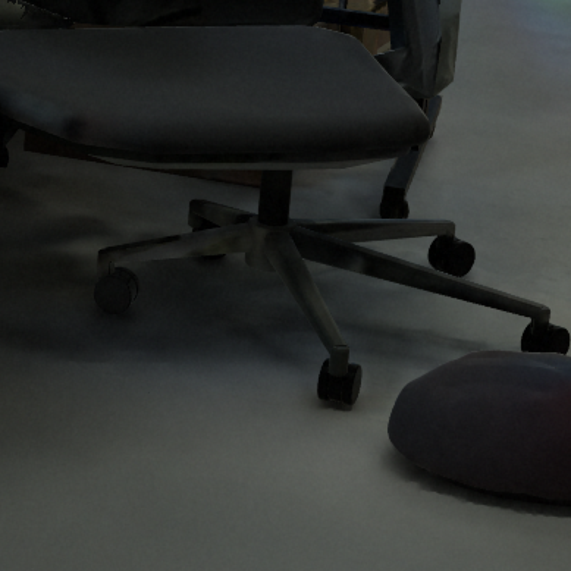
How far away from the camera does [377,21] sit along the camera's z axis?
5516mm

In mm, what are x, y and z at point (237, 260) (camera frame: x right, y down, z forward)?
(-78, -40, 5167)

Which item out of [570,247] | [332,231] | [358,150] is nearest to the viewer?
[358,150]

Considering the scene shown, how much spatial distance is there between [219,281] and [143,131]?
2.016 ft

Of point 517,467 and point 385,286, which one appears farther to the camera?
point 385,286

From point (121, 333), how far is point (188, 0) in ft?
1.907

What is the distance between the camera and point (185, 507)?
13.961 feet

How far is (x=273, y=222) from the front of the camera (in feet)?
16.041

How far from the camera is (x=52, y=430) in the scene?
445.7 centimetres

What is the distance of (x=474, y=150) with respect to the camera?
581.9cm

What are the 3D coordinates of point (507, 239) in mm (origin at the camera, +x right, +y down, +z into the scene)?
(374, -77, 5373)

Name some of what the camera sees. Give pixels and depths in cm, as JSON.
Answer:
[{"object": "bag", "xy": [557, 441], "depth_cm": 430.5}]

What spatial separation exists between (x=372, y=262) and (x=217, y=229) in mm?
245

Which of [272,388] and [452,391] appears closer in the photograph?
[452,391]

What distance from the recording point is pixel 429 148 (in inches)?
228.50

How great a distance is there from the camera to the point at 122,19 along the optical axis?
198.31 inches

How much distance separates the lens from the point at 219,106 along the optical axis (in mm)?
4599

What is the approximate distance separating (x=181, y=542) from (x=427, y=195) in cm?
153.5
